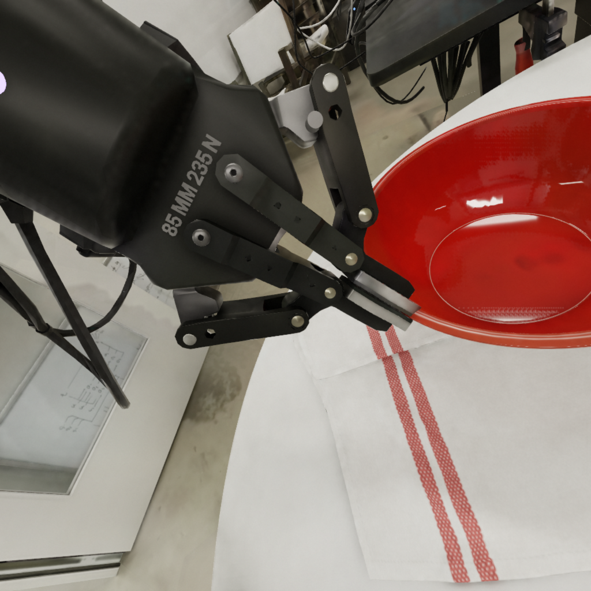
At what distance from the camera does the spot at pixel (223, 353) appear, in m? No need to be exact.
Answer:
About 1.46 m
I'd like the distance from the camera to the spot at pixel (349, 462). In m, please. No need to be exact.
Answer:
About 0.22 m
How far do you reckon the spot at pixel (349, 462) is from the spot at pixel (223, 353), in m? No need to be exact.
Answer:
About 1.31 m
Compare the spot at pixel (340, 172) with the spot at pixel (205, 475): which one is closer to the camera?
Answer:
The spot at pixel (340, 172)
